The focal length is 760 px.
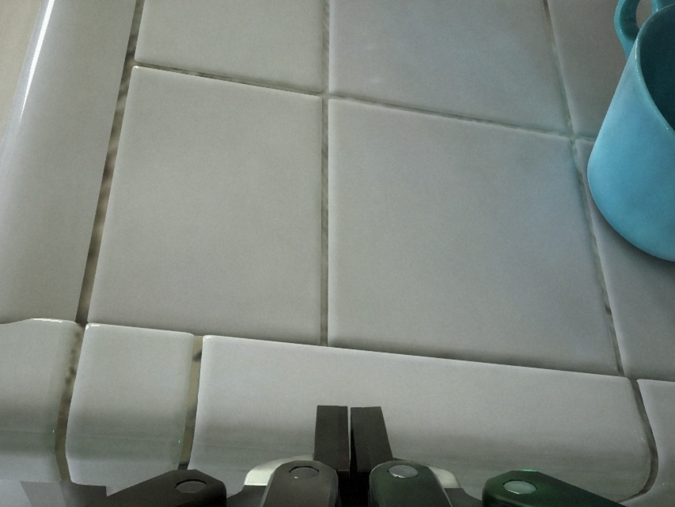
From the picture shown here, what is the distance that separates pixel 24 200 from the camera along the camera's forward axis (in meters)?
0.255

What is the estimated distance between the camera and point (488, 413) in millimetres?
256

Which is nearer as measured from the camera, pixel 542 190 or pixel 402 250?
pixel 402 250

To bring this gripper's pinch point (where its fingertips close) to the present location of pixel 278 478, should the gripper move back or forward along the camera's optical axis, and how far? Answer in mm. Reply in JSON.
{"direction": "back", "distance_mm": 48}

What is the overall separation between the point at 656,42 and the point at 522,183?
2.96 inches

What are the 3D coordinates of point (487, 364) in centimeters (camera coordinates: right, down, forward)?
(5.3, 3.9, 26.8)

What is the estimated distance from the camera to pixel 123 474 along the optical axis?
0.809ft

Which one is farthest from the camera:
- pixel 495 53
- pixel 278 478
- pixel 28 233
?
pixel 495 53

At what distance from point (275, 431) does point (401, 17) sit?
204 millimetres

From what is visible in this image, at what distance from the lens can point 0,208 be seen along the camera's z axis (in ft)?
0.830

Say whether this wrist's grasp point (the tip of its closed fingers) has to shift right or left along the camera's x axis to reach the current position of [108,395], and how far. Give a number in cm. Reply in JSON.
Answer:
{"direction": "left", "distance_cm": 7.1}

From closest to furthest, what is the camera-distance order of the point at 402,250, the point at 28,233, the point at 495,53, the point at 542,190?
the point at 28,233, the point at 402,250, the point at 542,190, the point at 495,53

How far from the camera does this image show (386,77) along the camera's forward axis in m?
0.327

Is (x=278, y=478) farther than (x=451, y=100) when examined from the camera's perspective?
No

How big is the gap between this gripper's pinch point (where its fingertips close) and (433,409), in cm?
8.2

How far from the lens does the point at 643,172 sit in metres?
0.278

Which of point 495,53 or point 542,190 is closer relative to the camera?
point 542,190

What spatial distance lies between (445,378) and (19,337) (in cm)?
13.9

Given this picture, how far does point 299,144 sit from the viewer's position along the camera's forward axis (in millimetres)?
298

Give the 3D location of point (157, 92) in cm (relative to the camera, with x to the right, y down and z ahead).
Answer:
(-7.0, -6.2, 29.4)

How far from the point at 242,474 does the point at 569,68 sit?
0.785ft

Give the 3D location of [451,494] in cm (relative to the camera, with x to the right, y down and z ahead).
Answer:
(2.0, 4.3, 13.5)

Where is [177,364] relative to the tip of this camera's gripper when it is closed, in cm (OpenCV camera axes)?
(-5.3, -1.0, 6.4)

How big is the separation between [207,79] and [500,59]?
0.137 m

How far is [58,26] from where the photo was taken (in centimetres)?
29.6

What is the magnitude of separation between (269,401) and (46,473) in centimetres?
7.8

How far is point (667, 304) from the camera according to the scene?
0.302 m
